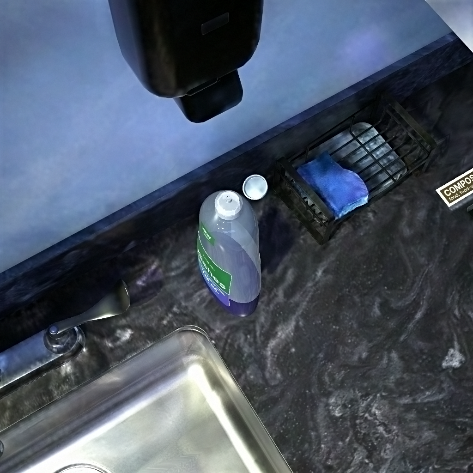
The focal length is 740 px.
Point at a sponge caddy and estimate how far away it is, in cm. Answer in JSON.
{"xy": [280, 191], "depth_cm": 105.7}
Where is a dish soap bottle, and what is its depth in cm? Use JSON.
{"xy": [218, 258], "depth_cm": 82.8}
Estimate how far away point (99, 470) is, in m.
1.050
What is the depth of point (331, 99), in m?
1.010
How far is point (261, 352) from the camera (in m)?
0.966
